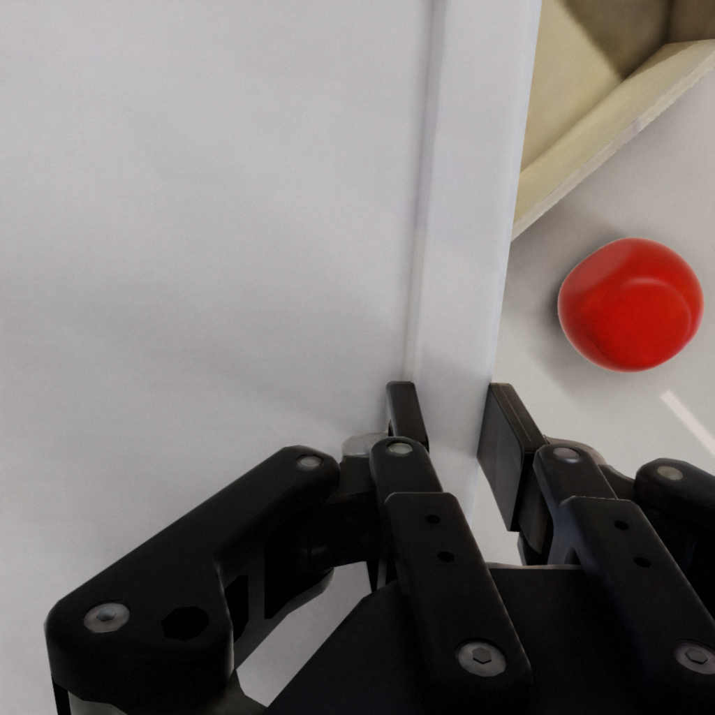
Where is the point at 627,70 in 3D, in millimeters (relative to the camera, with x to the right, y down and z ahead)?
(111, -118, 263)

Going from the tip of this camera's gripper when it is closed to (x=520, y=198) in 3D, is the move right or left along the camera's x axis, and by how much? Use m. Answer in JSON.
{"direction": "right", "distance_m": 0.041}

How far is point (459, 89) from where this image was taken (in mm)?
143

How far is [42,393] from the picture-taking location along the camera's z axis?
174 millimetres

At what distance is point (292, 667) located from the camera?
0.204m

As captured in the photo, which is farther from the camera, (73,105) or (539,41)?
(539,41)

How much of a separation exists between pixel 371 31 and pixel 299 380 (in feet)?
0.283

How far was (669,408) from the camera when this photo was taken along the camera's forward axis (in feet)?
1.086

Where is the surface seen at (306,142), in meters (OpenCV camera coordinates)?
(-0.012, -0.051, 0.152)

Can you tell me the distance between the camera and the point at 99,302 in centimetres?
16.6

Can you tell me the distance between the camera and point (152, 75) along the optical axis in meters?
0.147

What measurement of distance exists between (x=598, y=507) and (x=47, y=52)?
0.151m

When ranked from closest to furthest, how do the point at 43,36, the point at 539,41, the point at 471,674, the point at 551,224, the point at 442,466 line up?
the point at 471,674, the point at 43,36, the point at 442,466, the point at 539,41, the point at 551,224

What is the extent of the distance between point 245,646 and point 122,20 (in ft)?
0.439

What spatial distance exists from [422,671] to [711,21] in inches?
9.35

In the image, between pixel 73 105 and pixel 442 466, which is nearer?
pixel 73 105

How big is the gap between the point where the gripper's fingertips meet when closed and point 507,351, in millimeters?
162

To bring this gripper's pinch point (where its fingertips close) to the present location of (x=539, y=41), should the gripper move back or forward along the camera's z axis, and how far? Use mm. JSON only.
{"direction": "forward", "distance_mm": 88}

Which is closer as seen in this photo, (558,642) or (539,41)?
(558,642)

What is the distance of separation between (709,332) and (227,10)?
0.891ft

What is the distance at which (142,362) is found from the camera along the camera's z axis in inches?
6.73

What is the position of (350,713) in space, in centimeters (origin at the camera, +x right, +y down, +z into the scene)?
(-0.1, 4.0, 7.3)

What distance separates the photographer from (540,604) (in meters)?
0.091

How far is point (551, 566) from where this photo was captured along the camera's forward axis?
0.335 feet

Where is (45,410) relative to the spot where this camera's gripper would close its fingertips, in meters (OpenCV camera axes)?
(-0.109, -0.001, 0.003)

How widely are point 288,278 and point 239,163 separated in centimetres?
3.0

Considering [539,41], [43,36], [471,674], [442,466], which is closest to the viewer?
[471,674]
